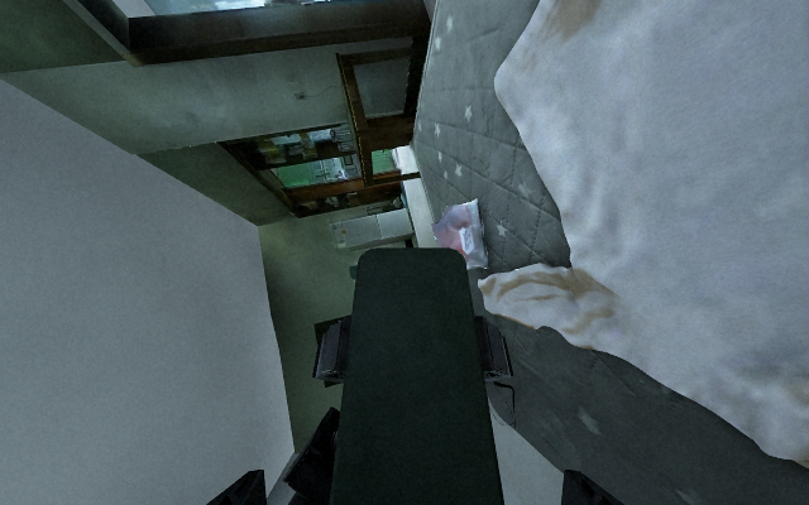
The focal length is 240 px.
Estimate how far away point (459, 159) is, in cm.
41.3
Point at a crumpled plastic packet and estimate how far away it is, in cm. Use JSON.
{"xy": [454, 227], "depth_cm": 38.3}
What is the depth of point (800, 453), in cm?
10.5
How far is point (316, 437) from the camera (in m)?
0.461
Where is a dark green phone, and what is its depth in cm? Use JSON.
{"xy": [397, 335], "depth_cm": 12.4}
